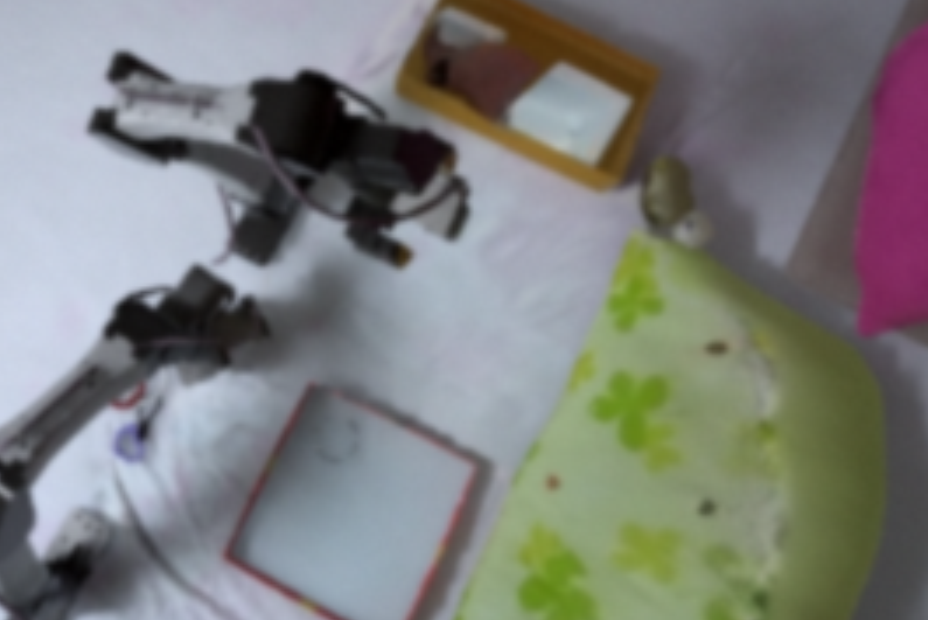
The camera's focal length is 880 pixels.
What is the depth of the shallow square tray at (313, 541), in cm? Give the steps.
True size: about 27.4 cm
Opposite edges: (262, 472), (437, 559)
Size in pixels = sqrt((437 - 262)^2 + (559 - 472)^2) = 195 px
Distance = focal length * true size / size in pixels = 880 * 27.4 / 195 = 123.7 cm
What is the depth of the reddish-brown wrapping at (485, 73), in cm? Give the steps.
True size: about 17.7 cm
Opposite edges: (427, 37), (521, 95)
Size in pixels = sqrt((521 - 427)^2 + (95 - 37)^2) = 110 px
Distance = focal length * true size / size in pixels = 880 * 17.7 / 110 = 141.6 cm
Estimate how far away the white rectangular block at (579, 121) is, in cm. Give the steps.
True size: about 14.4 cm
Opposite edges: (525, 94), (612, 138)
Size in pixels = sqrt((612 - 525)^2 + (138 - 94)^2) = 97 px
Distance = focal length * true size / size in pixels = 880 * 14.4 / 97 = 130.6 cm
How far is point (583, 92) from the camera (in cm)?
130.9
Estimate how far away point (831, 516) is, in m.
1.06
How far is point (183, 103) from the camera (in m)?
0.85
